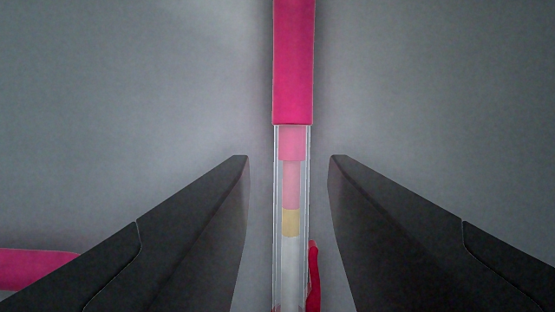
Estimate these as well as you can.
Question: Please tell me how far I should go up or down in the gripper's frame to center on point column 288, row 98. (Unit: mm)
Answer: Up: 19 millimeters.

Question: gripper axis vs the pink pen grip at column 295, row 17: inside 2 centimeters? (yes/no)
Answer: No.

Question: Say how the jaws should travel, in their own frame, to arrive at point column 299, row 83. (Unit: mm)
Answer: Right: 3 millimeters, up: 23 millimeters, forward: 8 millimeters.

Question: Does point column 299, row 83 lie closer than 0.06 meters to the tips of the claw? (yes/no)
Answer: Yes.

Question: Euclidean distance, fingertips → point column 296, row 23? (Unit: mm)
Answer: 39 millimeters.

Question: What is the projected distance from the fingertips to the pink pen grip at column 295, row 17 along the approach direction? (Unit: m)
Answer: 0.015 meters.

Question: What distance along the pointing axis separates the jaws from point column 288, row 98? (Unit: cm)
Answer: 0.6 centimeters.

